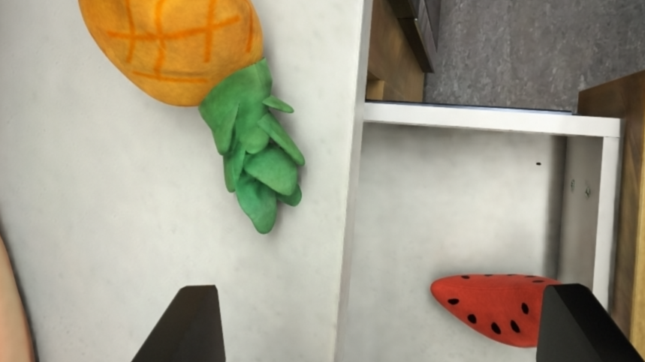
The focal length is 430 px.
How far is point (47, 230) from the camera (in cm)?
29.5
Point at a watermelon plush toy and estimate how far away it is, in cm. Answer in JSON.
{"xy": [501, 318], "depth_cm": 32.7}
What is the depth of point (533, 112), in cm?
37.9
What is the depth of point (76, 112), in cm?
29.3
